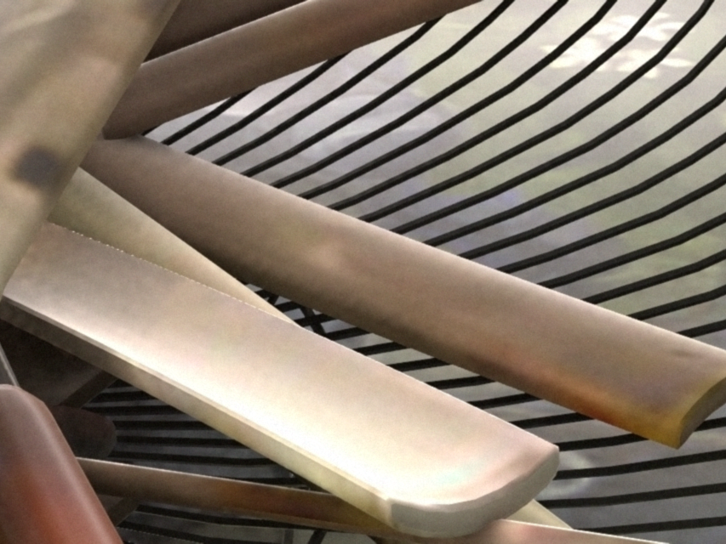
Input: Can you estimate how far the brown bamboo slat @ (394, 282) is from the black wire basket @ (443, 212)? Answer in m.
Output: About 0.058 m apart.
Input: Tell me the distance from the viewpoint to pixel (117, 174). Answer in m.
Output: The depth is 0.555 m.
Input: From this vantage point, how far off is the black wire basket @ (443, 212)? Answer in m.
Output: Around 0.561 m.
